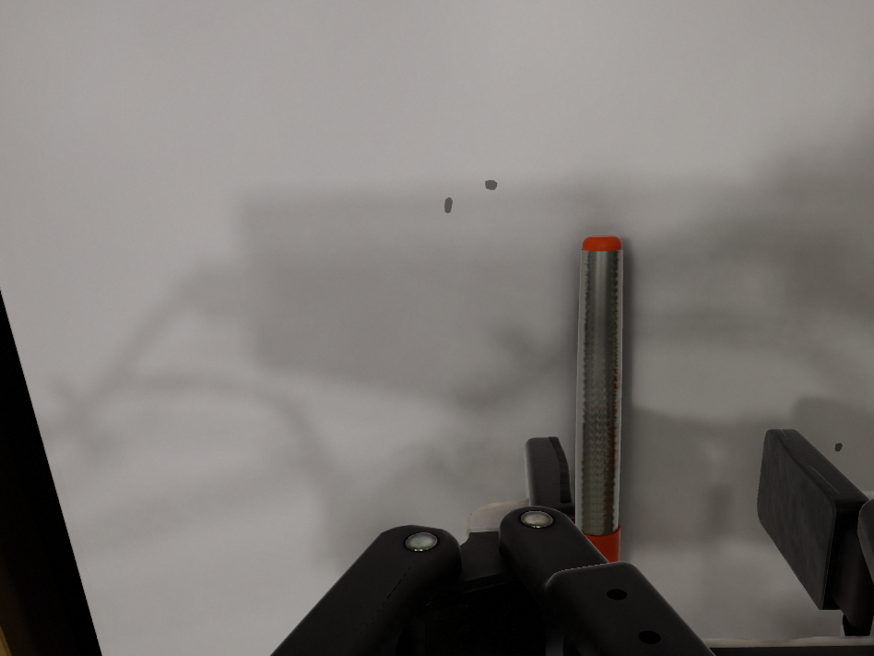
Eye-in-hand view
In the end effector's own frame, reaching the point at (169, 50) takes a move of 0.111 m left, 0.087 m up and 0.040 m forward.
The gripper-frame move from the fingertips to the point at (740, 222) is 0.025 m right, 0.048 m up and 0.039 m forward.
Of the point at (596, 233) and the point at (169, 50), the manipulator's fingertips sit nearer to the point at (596, 233).
